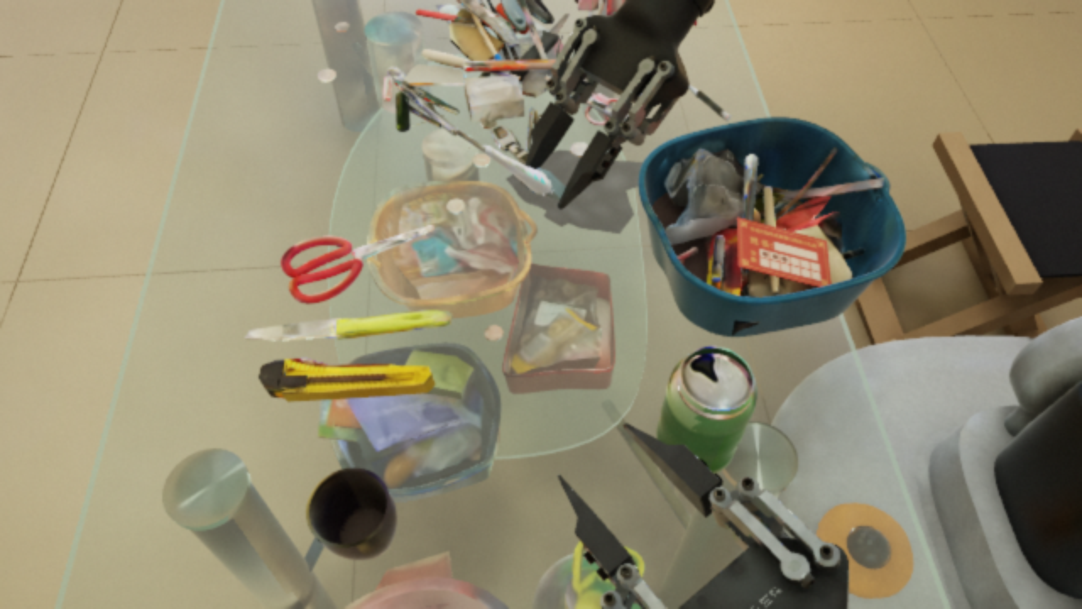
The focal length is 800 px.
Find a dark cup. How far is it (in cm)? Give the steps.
Position in the image: (354, 521)
Endpoints: (306, 514), (397, 514)
Apparent span = 397 - 306 = 91 px
Physical span ≈ 6.5 cm
Depth = focal length * physical span / apparent span = 800 * 6.5 / 91 = 57.1 cm
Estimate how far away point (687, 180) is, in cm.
75.3
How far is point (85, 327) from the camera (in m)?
1.257
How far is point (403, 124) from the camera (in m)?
0.894
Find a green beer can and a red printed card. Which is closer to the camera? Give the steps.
Green beer can: pixel (700, 400), depth ≈ 57.4 cm
Red printed card: pixel (754, 252), depth ≈ 70.5 cm
Comparison: 57.4 < 70.5
Closer to the camera: green beer can
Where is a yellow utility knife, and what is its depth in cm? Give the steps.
Position in the image: (340, 378)
Endpoints: (260, 380), (434, 380)
Apparent span = 434 - 260 = 174 px
Physical span ≈ 15.0 cm
Depth = focal length * physical span / apparent span = 800 * 15.0 / 174 = 69.0 cm
